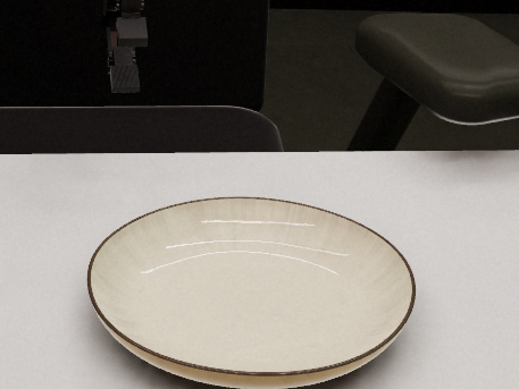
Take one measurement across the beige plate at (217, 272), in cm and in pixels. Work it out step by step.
Physical size ≈ 18.0 cm
Opposite edges: (88, 292), (415, 292)
Size in the image = 415 − 88 = 327 px
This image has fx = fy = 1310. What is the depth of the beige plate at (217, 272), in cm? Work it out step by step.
Distance from the camera = focal length × physical size / size in the image = 1310 × 18.0 / 327 = 72.1 cm
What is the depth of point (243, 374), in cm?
64.4
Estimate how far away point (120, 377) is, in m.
0.690
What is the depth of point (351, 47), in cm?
262.6
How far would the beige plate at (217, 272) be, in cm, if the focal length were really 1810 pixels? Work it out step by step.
Distance from the camera = focal length × physical size / size in the image = 1810 × 18.0 / 327 = 99.6 cm
